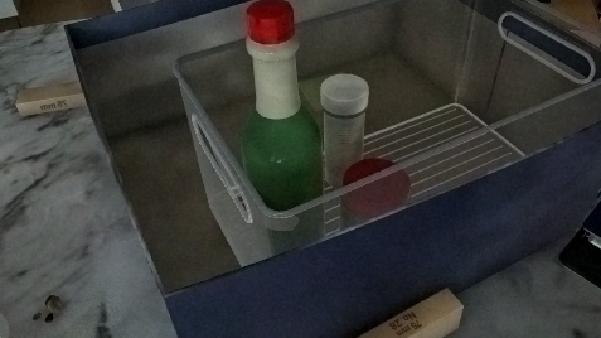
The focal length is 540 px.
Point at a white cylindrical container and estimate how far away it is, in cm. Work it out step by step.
Position in the image: (347, 153)
Opposite edges: (324, 146), (364, 146)
Size in the image = 364 − 324 = 40 px
True size ≈ 2.9 cm
Depth = focal length × true size / size in the image = 540 × 2.9 / 40 = 39.1 cm
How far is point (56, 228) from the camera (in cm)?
40.4
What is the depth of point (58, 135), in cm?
48.9
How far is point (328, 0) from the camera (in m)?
0.506
